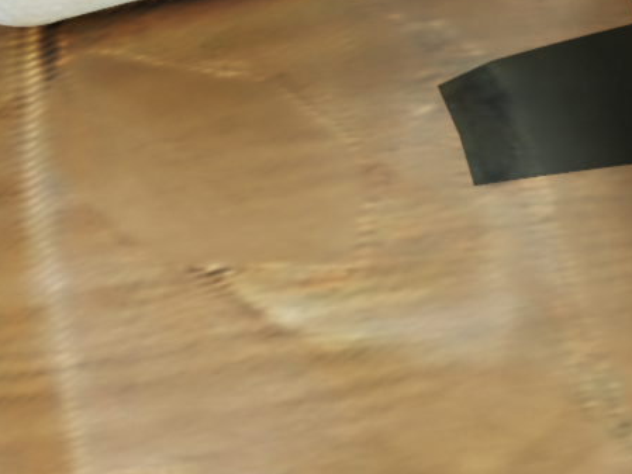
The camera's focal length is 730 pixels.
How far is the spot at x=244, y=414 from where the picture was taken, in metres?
~0.204 metres
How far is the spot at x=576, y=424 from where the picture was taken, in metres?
~0.191 metres
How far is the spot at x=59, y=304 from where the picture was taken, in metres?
~0.222 metres
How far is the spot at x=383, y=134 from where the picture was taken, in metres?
~0.226 metres
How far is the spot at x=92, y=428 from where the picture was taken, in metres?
~0.208 metres
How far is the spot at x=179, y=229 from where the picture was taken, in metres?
~0.224 metres
